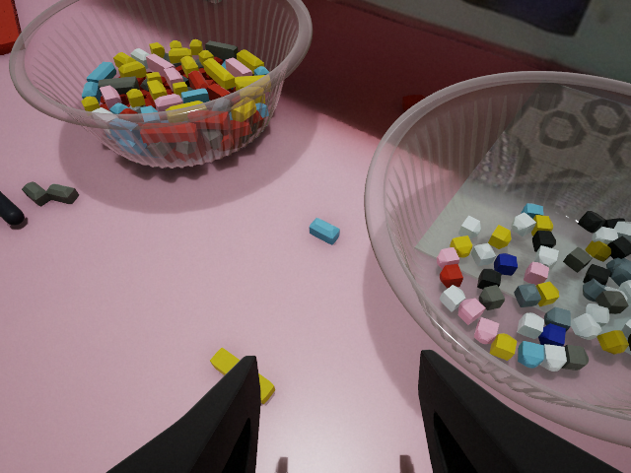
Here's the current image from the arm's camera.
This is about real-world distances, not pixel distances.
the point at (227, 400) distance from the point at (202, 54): 268 millimetres
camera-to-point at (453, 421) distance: 82 millimetres
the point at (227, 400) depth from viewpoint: 81 millimetres
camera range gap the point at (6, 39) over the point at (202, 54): 50 millimetres
